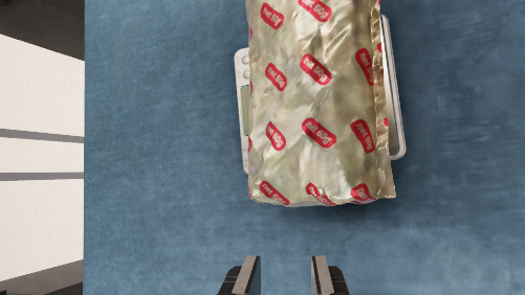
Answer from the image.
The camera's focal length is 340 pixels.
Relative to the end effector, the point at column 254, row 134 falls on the left.
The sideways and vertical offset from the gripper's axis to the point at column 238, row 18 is 4.5cm left and 16.0cm up.
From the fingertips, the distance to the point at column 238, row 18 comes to 22.0cm.
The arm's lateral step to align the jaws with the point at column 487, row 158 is 12.9cm right.
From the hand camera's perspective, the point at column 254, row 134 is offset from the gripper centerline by 6.6cm up.
